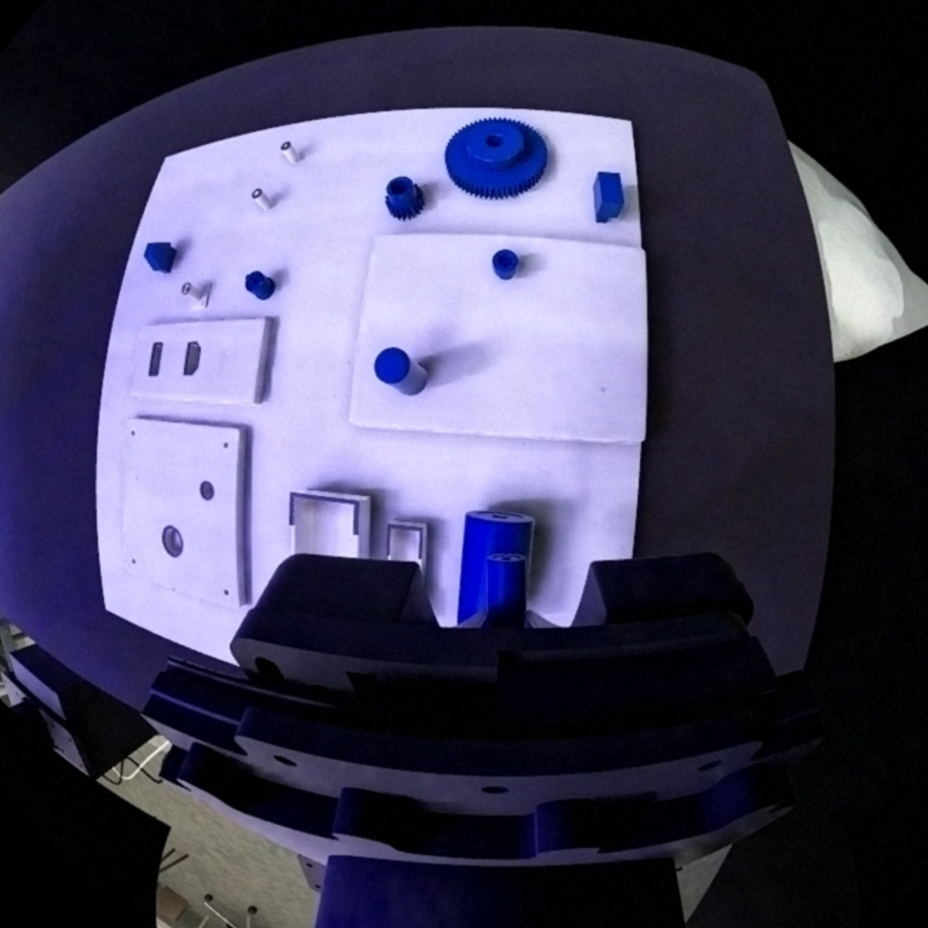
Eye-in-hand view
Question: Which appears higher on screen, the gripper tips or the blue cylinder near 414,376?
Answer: the blue cylinder near 414,376

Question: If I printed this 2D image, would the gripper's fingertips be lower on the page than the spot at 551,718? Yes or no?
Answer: no

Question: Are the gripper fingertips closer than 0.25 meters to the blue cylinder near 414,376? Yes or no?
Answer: yes

